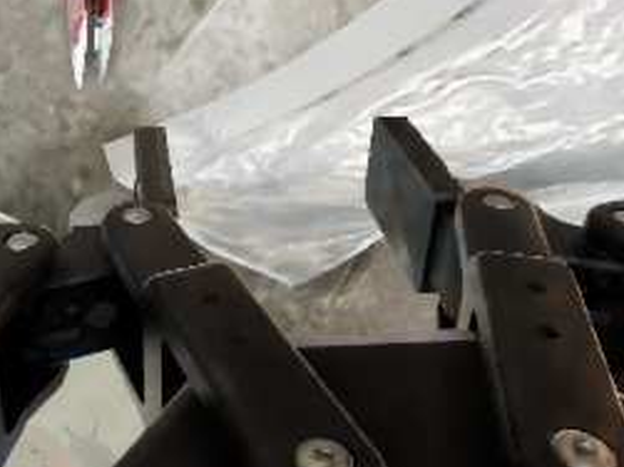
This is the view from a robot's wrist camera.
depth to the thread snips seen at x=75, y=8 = 14 inches
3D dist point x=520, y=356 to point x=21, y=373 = 3 inches
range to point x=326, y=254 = 17 inches
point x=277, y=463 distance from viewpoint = 3 inches
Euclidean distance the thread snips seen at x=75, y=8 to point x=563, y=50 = 8 inches
